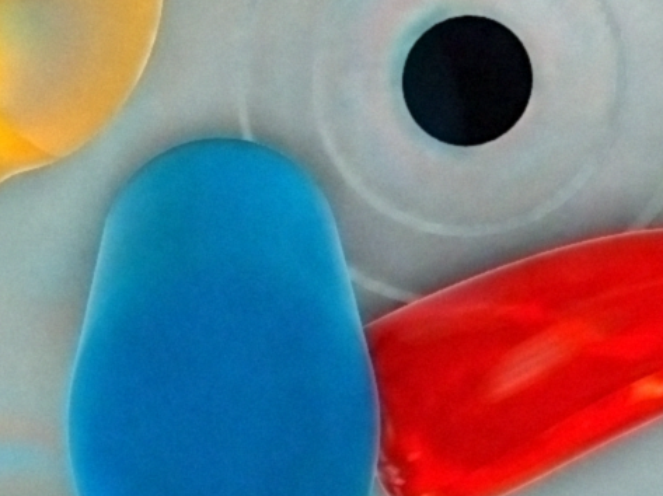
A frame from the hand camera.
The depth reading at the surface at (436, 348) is 19.1 cm.
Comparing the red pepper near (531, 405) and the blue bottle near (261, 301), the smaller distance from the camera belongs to the blue bottle.
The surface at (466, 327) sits 19.2 cm from the camera.
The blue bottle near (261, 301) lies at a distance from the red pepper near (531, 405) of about 5.5 cm.
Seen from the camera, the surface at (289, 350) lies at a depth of 14.1 cm.
